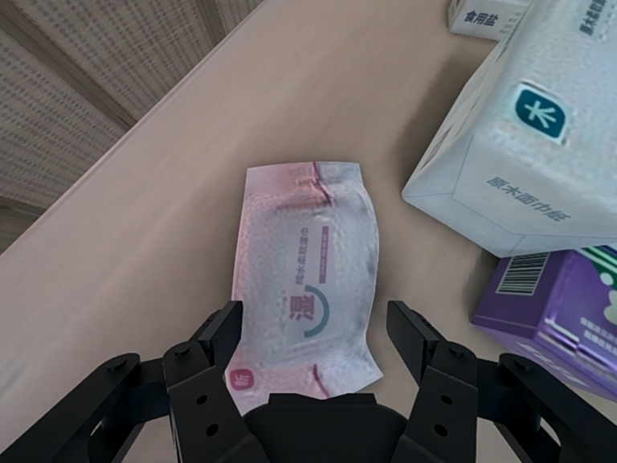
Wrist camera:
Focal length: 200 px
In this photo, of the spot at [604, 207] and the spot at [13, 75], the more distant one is the spot at [13, 75].
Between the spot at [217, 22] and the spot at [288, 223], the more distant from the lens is the spot at [217, 22].
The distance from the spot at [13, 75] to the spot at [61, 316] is 894 mm.
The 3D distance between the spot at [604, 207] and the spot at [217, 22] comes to 1135 mm.
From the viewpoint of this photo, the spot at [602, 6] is 108 mm away.
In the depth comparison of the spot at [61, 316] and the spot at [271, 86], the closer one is the spot at [61, 316].
